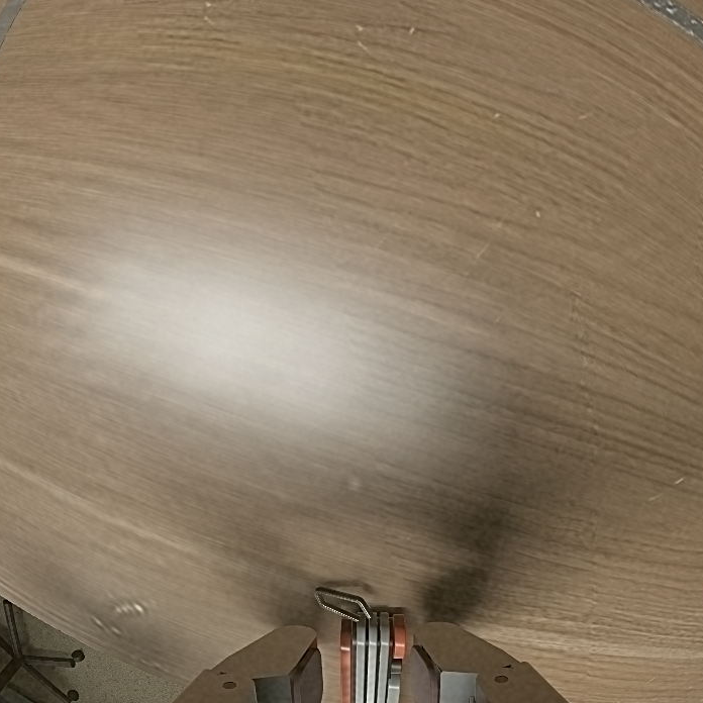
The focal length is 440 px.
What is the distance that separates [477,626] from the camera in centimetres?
18.8

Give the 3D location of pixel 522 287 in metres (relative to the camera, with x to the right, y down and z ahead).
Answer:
(0.068, -0.027, 0.169)

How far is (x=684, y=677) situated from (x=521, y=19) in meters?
0.422

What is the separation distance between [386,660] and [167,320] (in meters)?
0.180

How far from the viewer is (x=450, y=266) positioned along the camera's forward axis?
0.553 ft

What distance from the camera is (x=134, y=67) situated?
0.528ft

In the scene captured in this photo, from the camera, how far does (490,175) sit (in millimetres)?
164

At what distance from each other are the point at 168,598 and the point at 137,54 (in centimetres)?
27.0

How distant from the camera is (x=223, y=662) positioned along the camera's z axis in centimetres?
13.2

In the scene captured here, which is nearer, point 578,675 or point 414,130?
point 414,130

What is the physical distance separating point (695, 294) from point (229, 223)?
0.211 m

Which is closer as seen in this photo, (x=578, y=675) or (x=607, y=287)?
(x=607, y=287)

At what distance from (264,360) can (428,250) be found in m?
0.078

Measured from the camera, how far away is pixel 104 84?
162 mm

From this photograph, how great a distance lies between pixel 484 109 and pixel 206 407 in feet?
0.557

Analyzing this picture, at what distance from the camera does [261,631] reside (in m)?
0.192

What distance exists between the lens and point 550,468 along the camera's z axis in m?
0.177

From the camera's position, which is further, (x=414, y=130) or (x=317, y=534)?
(x=317, y=534)

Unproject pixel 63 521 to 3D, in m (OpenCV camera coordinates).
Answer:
(-0.155, 0.085, 0.189)

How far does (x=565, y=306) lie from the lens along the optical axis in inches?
6.64

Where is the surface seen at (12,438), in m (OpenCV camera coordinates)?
(-0.180, 0.040, 0.184)
